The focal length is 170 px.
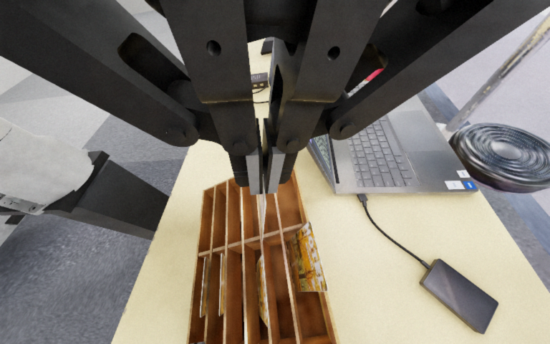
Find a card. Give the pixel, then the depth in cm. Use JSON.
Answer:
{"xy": [301, 263], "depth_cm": 17.6}

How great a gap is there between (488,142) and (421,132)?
2.196 feet

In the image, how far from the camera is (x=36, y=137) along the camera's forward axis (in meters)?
0.37

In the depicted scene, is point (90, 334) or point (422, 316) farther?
point (90, 334)

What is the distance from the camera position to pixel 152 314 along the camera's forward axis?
26.5cm

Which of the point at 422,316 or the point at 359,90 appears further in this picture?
the point at 422,316

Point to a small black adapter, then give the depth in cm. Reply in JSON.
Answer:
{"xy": [468, 304], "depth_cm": 21.6}

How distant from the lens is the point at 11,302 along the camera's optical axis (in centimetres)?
101.2

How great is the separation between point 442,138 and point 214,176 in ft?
1.63

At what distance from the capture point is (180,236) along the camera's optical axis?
32.6 centimetres

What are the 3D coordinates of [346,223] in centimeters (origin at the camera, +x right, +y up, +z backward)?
(12.7, -9.1, -29.9)

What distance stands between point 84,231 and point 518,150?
2.45m

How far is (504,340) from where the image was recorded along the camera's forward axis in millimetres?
204

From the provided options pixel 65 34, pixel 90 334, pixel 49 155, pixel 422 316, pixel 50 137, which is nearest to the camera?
pixel 65 34

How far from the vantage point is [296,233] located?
0.19m

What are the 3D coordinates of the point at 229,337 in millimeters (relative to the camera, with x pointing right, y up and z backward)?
(-46, -166, -169)

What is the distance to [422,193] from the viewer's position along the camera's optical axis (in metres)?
0.30

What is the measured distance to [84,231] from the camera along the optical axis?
1.20m

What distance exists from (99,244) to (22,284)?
47.0cm
